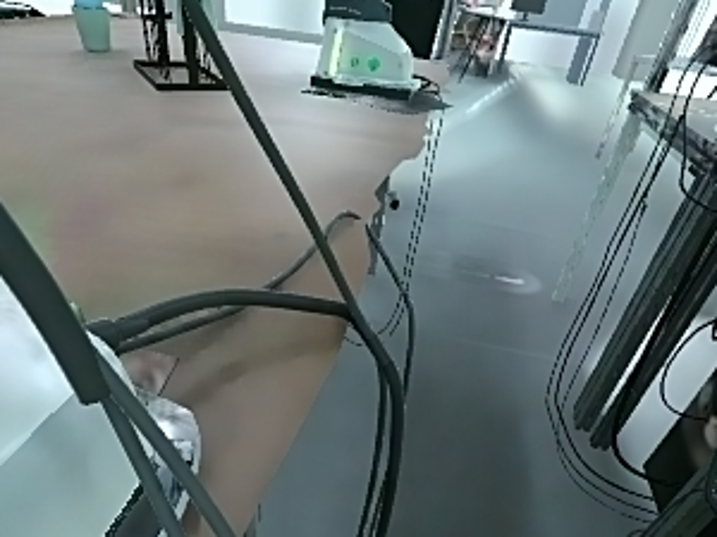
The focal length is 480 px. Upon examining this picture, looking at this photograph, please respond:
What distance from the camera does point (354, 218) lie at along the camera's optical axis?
1.655ft

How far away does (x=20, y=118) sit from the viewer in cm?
67.9

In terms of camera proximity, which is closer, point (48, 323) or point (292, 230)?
point (48, 323)

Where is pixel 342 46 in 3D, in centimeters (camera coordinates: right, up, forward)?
(-4.1, 40.9, 101.0)

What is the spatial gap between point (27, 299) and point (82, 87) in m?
0.89

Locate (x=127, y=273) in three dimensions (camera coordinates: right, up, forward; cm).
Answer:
(-18.1, -1.0, 36.7)

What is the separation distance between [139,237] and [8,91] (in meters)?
0.57

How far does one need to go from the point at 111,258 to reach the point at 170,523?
0.28m

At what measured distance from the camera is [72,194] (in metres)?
0.48

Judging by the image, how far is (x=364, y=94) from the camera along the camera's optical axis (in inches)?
40.30

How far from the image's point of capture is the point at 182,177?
21.62 inches

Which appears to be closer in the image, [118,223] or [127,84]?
[118,223]

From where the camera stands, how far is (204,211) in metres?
0.48

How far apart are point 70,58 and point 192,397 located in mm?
1088

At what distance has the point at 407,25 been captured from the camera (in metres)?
2.45

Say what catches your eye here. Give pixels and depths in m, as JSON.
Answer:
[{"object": "black wire rack", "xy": [190, 39], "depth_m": 0.886}]

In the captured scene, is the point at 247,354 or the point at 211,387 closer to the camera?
the point at 211,387

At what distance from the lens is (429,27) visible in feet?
7.88
